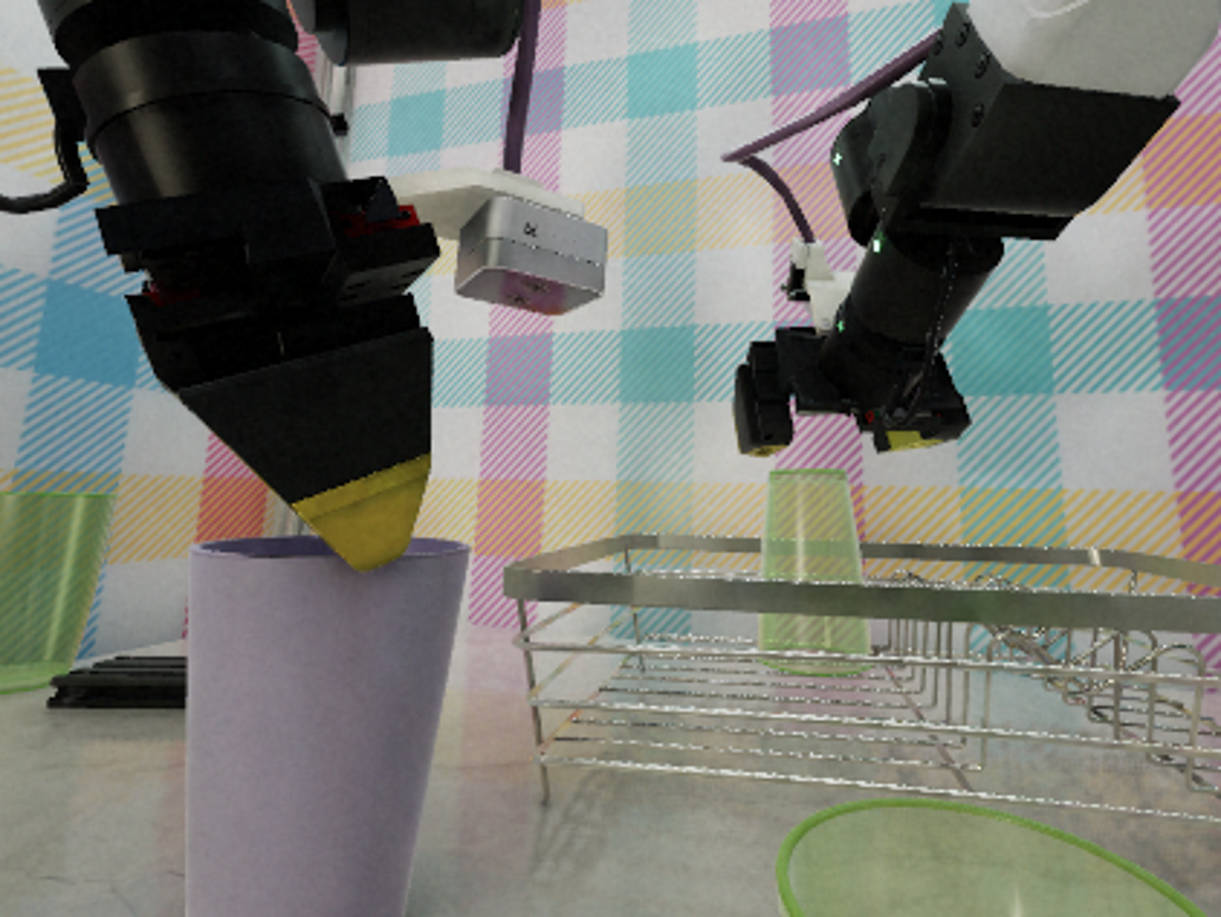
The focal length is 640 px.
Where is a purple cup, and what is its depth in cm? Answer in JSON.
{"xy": [276, 883], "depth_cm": 18.0}
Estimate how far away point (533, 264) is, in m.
0.197
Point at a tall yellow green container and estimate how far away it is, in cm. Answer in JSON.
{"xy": [21, 539], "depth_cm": 46.0}
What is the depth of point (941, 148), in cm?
24.3
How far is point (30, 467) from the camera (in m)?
0.572
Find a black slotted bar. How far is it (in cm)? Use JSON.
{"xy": [140, 692], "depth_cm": 43.7}
